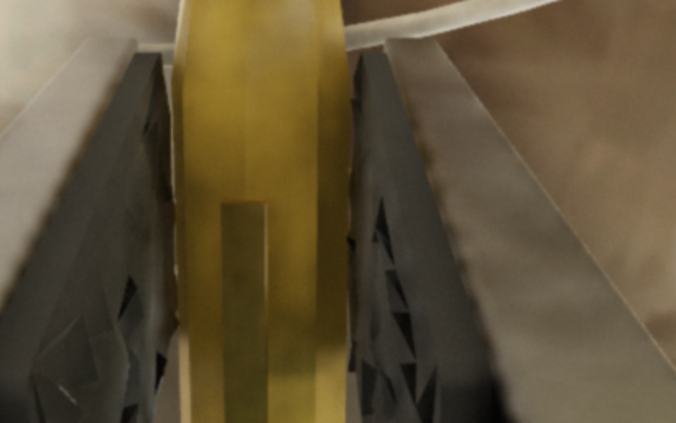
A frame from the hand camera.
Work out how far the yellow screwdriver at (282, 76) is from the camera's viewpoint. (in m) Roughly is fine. 0.07 m.
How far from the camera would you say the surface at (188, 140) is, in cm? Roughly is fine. 7 cm.
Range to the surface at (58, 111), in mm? 59 mm.
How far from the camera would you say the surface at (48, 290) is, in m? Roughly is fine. 0.04 m.
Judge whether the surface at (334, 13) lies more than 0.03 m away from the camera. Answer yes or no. Yes.
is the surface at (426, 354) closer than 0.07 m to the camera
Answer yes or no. Yes.
